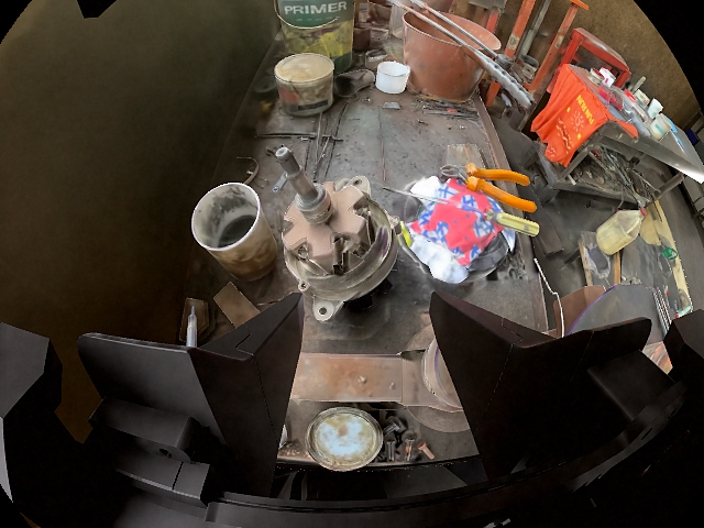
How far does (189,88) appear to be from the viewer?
0.39 metres

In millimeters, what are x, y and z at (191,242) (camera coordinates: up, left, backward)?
(43, 318, -507)

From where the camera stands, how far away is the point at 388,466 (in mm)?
281

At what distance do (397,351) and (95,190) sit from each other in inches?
17.10

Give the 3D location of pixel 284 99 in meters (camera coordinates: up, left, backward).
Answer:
(0.312, 0.128, -0.471)

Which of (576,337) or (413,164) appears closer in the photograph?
(576,337)

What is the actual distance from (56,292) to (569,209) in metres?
2.17

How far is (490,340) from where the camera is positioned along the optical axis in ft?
0.23

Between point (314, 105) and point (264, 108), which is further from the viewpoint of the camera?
point (264, 108)

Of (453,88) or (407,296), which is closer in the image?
(407,296)

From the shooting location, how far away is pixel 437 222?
364mm

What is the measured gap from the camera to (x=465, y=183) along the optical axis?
15.09 inches

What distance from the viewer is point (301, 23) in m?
0.43

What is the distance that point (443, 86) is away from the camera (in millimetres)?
491

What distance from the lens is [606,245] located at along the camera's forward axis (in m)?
1.02

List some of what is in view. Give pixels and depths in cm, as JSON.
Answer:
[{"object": "beige lidded tub", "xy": [305, 99], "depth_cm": 46.0}, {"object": "alternator rotor", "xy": [336, 233], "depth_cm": 28.2}, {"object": "shallow round tin", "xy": [334, 431], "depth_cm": 27.7}, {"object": "yellowish plastic bottle", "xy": [627, 230], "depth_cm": 88.2}, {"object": "open metal can", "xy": [248, 257], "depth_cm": 31.7}]

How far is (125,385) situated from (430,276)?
377 millimetres

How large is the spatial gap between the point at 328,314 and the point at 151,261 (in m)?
0.31
